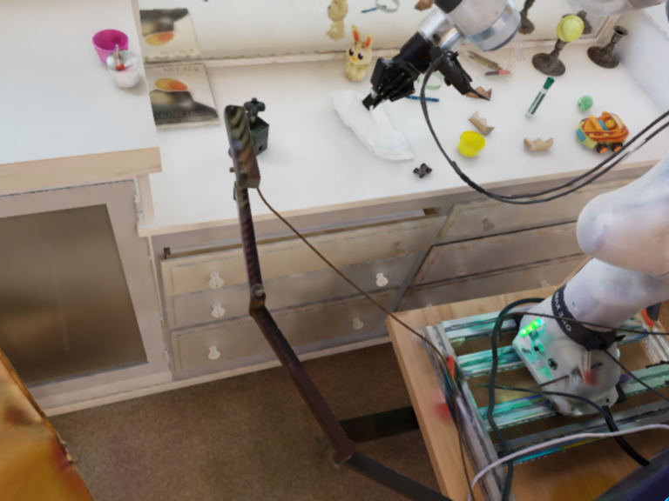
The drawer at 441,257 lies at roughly 1.56 m from the camera.
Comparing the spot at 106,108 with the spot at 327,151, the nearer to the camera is the spot at 106,108.
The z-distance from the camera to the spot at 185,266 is 1.18 m.
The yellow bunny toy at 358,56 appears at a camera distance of 1.33 m.
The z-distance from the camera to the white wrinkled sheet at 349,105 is 1.24 m.
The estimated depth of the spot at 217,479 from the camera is 1.66 m.
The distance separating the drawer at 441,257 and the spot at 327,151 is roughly 0.49 m.
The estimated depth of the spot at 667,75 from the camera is 1.52 m.
